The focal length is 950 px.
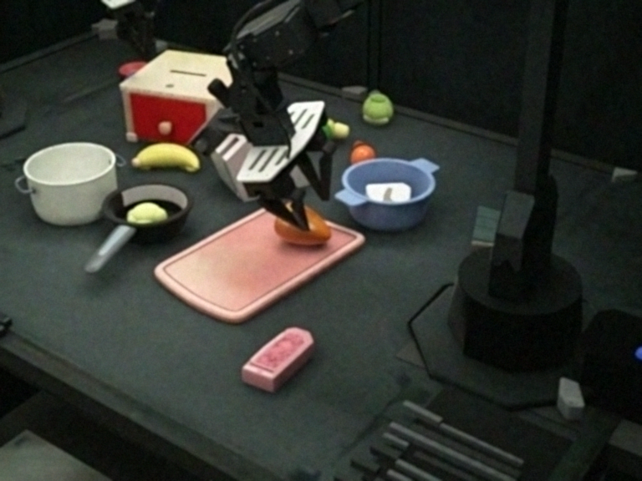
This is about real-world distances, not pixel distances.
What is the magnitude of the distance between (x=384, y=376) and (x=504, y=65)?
0.648 metres

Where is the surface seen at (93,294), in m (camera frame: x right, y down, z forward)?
(-0.256, 0.061, 1.070)

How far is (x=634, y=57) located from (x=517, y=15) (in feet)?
0.587

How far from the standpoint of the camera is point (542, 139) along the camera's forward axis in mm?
853

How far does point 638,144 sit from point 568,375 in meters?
0.532

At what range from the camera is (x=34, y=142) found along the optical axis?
139.5cm

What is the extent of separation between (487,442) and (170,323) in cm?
36.3

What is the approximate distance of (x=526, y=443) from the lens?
0.863 meters

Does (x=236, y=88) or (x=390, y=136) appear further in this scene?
(x=390, y=136)

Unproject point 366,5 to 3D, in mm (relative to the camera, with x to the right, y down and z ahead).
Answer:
(69, -357, 1446)

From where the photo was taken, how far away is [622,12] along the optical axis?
1.275 m

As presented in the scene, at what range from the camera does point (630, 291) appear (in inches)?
42.07

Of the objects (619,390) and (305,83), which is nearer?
(619,390)

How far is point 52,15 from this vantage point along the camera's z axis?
178.4 centimetres

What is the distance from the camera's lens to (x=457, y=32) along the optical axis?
1.441 metres

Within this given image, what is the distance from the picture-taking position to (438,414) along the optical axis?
0.895m

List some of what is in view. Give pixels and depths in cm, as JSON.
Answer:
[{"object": "yellow banana", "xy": [169, 152], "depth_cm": 131.0}, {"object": "black frying pan", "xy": [165, 194], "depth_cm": 121.1}, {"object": "white pot", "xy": [61, 193], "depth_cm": 116.2}, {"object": "dark grey slatted rack", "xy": [419, 434], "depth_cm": 86.1}, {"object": "pink cutting board", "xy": [239, 285], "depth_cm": 106.8}, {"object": "blue pot", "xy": [354, 176], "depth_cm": 122.3}]

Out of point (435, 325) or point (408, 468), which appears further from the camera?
point (435, 325)
